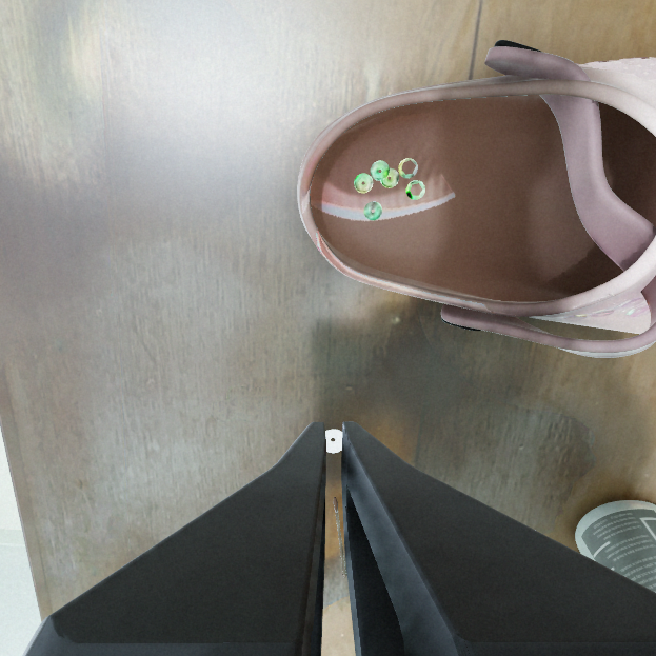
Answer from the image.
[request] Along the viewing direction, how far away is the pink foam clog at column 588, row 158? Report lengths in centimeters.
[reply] 12.3 centimeters
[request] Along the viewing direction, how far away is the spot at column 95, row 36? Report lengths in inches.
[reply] 6.0 inches
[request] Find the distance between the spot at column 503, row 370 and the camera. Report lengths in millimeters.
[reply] 195 millimeters
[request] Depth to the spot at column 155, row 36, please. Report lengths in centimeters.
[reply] 15.4 centimeters
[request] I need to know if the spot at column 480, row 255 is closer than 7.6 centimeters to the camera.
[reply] No
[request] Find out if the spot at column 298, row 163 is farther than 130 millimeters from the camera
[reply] Yes
